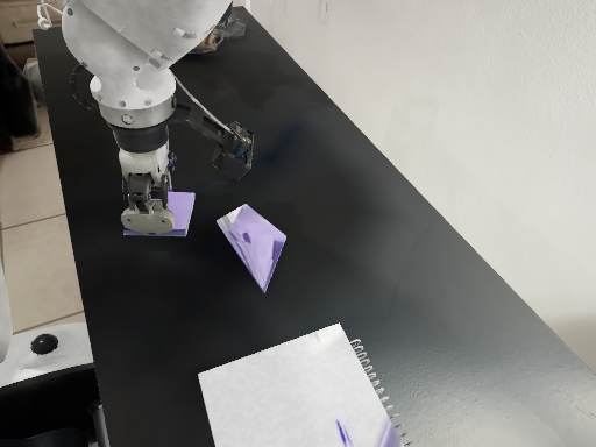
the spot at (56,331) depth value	91.0 cm
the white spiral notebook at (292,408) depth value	40.1 cm
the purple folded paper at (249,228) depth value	57.5 cm
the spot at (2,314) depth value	46.3 cm
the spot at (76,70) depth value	47.5 cm
